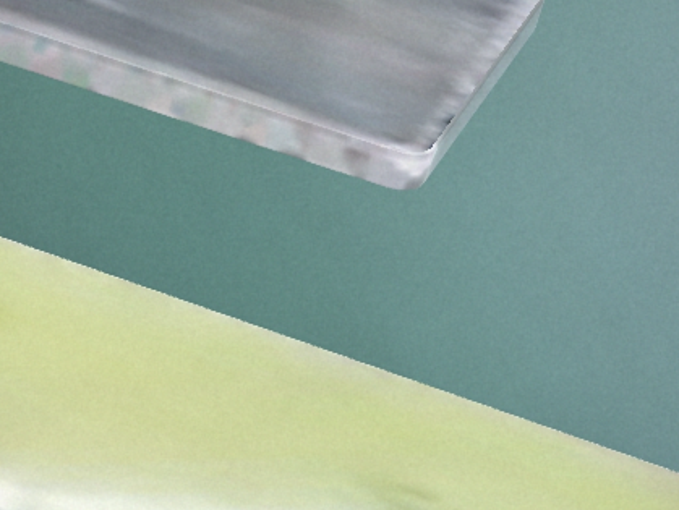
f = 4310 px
**Question:** Point 386,387 from the translucent phone cover at pixel 321,80, distance? [inches] No need to be exact.
**Answer:** 3 in.

**Question:** whether point 80,72 is farther from the viewer than point 418,468
Reply YES or NO.
**Answer:** YES.

**Question:** Which of point 336,391 or the translucent phone cover at pixel 321,80 is the shorter distance from the camera?
**Answer:** Point 336,391.

**Question:** Point 386,387 is how far from the camera? [inches] No need to be exact.
**Answer:** 19 in.

